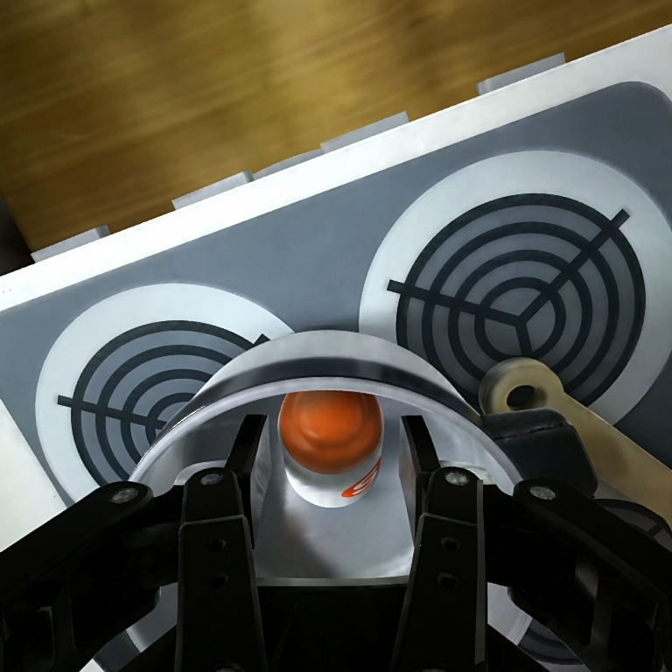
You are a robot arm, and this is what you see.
Operator: from the fingertips, is point [388, 429] under 2 centimetres away
[1] Yes [2] No
Robot: [2]
Operator: Which way is point [367, 343] from the gripper, left or right?
[1] left [2] right
Robot: [2]
Operator: Given the gripper's current pointing direction, how far ahead of the fingertips is point [367, 343]?
Robot: 0.8 centimetres
Operator: Fingertips to point [532, 365]: how far?
[1] 25.0 centimetres [2] 45.2 centimetres [3] 13.9 centimetres [4] 7.7 centimetres
Robot: [4]
Operator: Would you say the end effector should go up or down, in its camera view, to point directly at point [367, 343]?
[1] down [2] up
Robot: [2]
